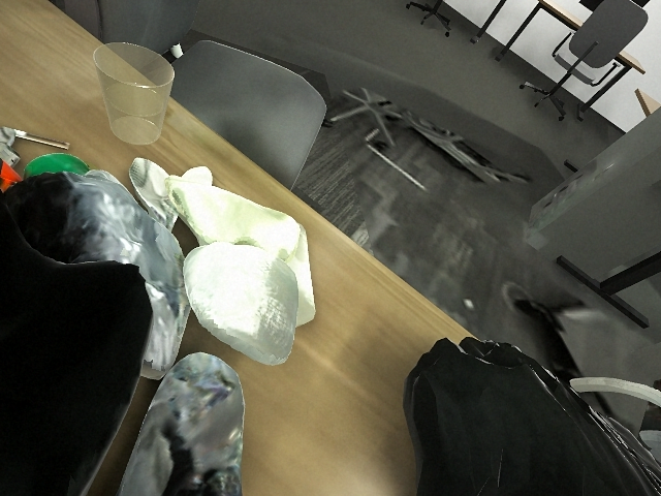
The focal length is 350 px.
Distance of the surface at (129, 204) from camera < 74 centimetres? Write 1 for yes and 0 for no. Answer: 1
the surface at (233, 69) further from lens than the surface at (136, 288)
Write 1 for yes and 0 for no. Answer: 1
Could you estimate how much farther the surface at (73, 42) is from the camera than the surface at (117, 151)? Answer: 8.4 centimetres
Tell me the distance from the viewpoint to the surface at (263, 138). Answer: 84.8 centimetres
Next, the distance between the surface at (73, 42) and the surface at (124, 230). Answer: 45.4 centimetres
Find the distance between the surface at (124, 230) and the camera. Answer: 32.4 centimetres
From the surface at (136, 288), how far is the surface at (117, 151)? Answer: 29.5 centimetres
